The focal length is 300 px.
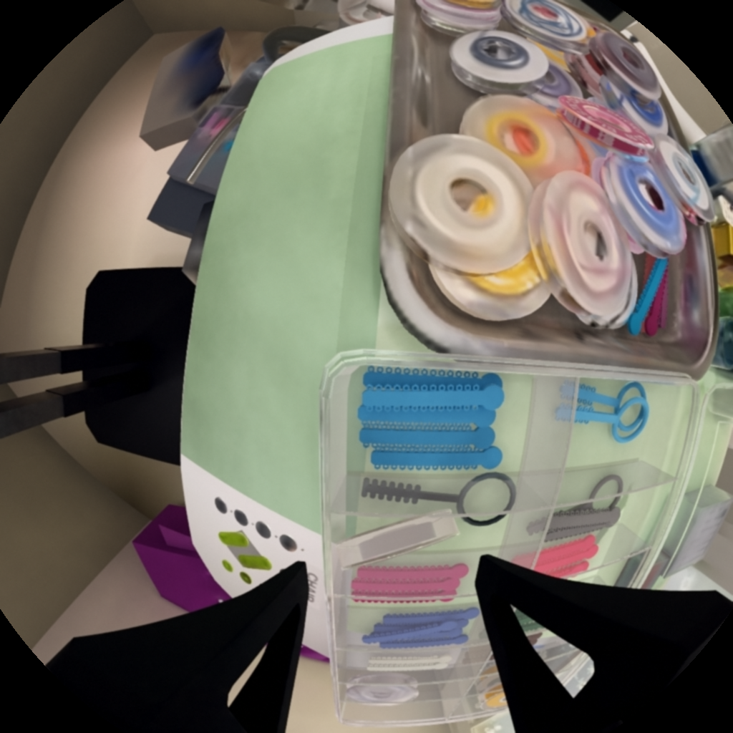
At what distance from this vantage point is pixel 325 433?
92 millimetres

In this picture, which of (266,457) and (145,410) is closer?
(266,457)

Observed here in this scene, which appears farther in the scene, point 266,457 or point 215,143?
point 215,143

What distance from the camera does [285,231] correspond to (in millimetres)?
137

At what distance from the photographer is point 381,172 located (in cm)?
11.7

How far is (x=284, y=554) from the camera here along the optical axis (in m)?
0.15

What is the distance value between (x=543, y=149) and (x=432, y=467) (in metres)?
0.15

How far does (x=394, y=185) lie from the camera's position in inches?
3.53

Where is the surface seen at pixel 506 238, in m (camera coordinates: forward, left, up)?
(0.092, -0.049, 0.045)

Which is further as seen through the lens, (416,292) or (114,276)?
(114,276)

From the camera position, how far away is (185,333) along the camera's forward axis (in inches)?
29.55

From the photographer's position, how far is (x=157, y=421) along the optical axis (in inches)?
30.33

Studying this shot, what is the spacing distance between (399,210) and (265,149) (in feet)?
0.38

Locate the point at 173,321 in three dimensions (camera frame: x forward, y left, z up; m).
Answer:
(0.744, 0.556, 0.131)

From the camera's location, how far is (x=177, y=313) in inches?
29.26

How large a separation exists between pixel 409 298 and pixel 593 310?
2.78 inches

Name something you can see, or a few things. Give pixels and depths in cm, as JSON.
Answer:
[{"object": "elastic spool", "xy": [585, 279], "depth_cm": 8.7}, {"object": "blue ligature stick", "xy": [371, 435], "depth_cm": 12.4}]

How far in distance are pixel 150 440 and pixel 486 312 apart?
1024 mm
